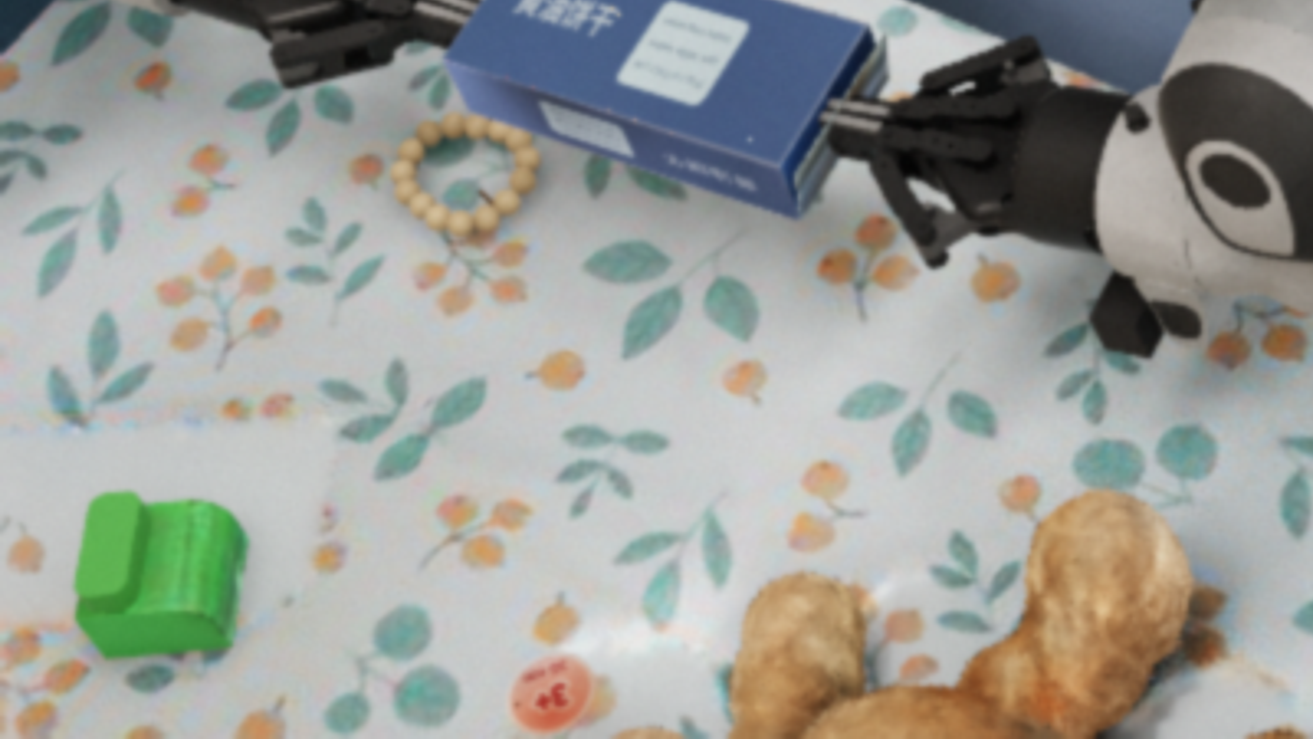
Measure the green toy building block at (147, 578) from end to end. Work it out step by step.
True size ~ 8.1 cm
Edge pixels: (76, 569), (238, 591)
Size in pixels = sqrt((238 - 76)**2 + (591 - 569)**2) = 163 px
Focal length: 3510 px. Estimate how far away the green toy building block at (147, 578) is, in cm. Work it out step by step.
Depth = focal length * true size / size in pixels = 3510 * 8.1 / 163 = 174.4 cm
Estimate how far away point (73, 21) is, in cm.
203.3
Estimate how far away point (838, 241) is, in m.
1.810
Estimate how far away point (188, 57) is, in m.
1.995
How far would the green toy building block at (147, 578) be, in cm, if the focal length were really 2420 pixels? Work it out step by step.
Depth = focal length * true size / size in pixels = 2420 * 8.1 / 163 = 120.3 cm
